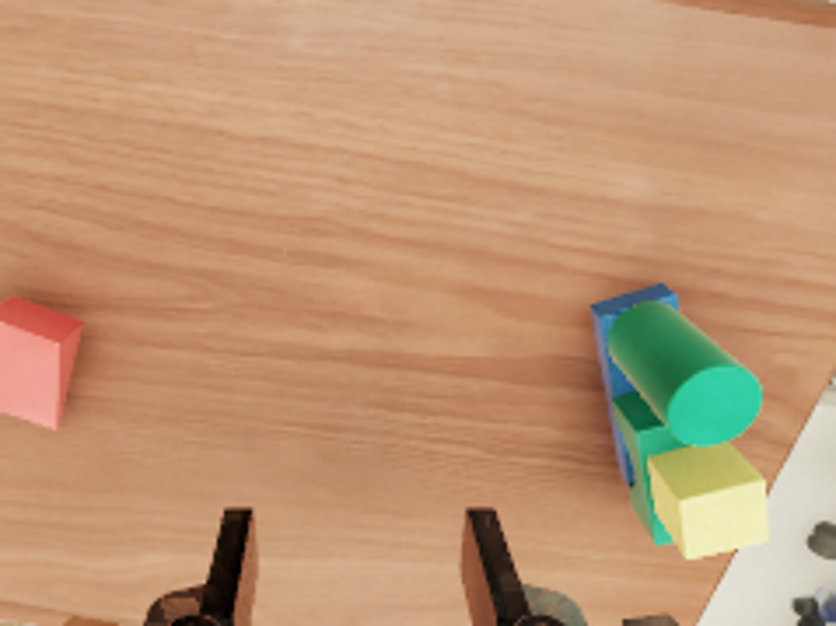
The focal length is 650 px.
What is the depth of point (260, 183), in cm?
25.3
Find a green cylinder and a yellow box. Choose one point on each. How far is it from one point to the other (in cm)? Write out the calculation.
Green cylinder: pixel (652, 344), depth ≈ 23.0 cm
Yellow box: pixel (729, 501), depth ≈ 22.8 cm
Difference across the image ≈ 6.1 cm
Depth difference = 23.0 − 22.8 = 0.2 cm
Distance = √(difference across the image² + depth difference²) = √(6.1² + 0.2²) = 6.1 cm
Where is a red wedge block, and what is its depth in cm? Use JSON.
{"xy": [22, 361], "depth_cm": 27.2}
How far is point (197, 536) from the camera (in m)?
0.338
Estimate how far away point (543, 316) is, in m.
0.276
